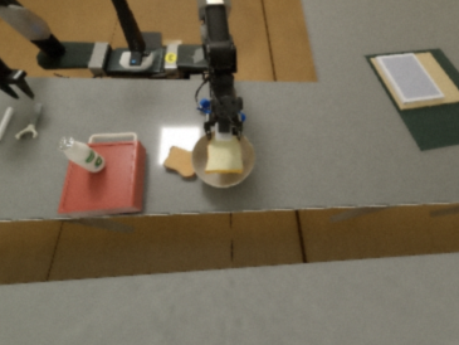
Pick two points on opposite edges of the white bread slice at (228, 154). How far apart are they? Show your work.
True span ≈ 10.0 cm
Edge pixels: (207, 154), (241, 154)
Span in the image = 241 − 207 = 34 px
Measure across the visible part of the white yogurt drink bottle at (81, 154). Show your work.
True span ≈ 13.5 cm
Edge pixels: (59, 139), (102, 168)
Span in the image = √((102 − 59)² + (168 − 139)²) = 52 px
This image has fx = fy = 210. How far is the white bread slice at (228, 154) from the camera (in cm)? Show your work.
Depth = focal length × true span / span in the image = 210 × 10.0 / 34 = 61.8 cm
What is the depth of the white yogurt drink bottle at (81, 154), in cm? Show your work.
Depth = focal length × true span / span in the image = 210 × 13.5 / 52 = 54.5 cm
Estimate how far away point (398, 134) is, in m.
0.839
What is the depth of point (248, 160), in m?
0.696
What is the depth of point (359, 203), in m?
0.710
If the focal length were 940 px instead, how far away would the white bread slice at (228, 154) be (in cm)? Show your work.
Depth = focal length × true span / span in the image = 940 × 10.0 / 34 = 276.5 cm
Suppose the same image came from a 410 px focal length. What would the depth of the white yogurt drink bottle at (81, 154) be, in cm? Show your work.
Depth = focal length × true span / span in the image = 410 × 13.5 / 52 = 106.4 cm
